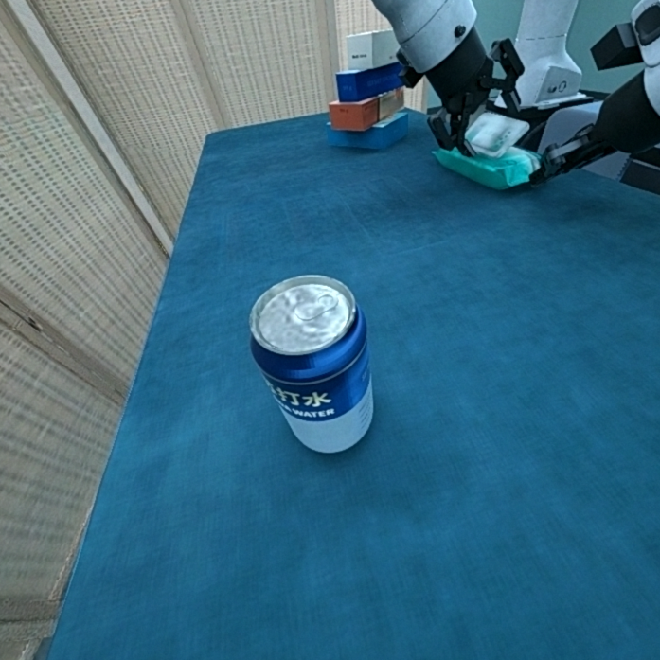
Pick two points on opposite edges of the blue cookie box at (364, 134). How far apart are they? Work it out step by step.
Physical size ≈ 21.3 cm
Opposite edges: (327, 140), (408, 128)
Size in the image = sqrt((408 - 327)^2 + (140 - 128)^2) = 82 px
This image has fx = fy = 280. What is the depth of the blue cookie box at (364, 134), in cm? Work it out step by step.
Depth = focal length * physical size / size in the image = 280 * 21.3 / 82 = 72.7 cm
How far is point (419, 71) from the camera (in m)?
0.399
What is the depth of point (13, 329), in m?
0.656
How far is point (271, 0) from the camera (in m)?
1.100
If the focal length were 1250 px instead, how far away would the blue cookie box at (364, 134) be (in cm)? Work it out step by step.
Depth = focal length * physical size / size in the image = 1250 * 21.3 / 82 = 324.7 cm
